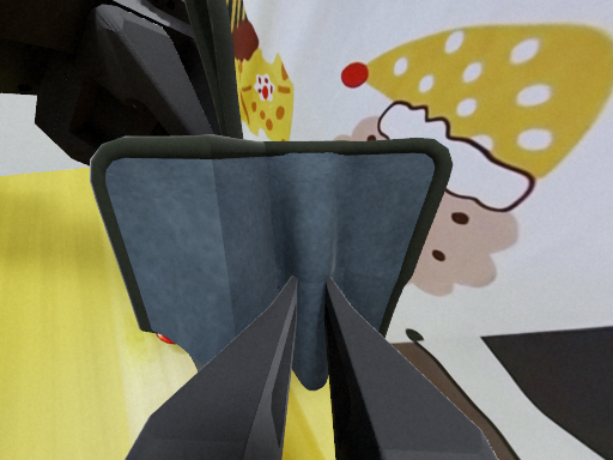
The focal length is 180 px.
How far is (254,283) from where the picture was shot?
0.247ft

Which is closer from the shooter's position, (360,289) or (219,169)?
(219,169)

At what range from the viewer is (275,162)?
8.1cm

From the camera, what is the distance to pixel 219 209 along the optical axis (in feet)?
0.166

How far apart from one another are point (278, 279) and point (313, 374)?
58 mm

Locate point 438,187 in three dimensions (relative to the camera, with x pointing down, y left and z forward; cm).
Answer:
(-1.7, -5.3, 7.4)

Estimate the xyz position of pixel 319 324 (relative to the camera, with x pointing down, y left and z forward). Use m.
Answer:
(0.051, -0.007, 0.100)

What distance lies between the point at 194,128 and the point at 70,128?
49mm

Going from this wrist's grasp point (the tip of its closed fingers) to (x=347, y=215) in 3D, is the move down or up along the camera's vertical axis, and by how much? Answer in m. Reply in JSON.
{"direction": "up", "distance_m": 0.039}

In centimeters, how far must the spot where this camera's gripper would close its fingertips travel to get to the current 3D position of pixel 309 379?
5.6

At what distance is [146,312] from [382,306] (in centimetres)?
11.1

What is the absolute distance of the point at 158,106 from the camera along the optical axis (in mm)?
65

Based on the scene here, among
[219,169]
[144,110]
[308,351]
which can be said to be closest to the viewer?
[219,169]

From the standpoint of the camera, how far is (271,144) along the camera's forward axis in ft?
0.257

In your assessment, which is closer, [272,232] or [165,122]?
[165,122]

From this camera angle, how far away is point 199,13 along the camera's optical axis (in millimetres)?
45

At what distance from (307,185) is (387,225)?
1.72 inches

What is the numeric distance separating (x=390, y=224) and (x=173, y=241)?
8.7cm

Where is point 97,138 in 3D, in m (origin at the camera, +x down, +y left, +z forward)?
(-0.039, 0.090, 0.079)

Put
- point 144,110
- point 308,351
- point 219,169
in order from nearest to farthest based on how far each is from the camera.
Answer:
point 219,169, point 144,110, point 308,351

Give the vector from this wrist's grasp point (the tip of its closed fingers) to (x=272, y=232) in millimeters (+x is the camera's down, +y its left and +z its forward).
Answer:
(-29, 20, -11)

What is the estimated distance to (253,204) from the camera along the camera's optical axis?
71 millimetres

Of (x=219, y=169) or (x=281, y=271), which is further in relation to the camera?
(x=281, y=271)

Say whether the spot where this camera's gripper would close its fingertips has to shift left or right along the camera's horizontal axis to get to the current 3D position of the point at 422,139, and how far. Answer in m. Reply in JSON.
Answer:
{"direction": "right", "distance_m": 0.043}

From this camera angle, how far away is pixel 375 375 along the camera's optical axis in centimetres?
4.2

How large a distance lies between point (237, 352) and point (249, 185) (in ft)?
0.171

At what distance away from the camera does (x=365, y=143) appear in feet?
0.273
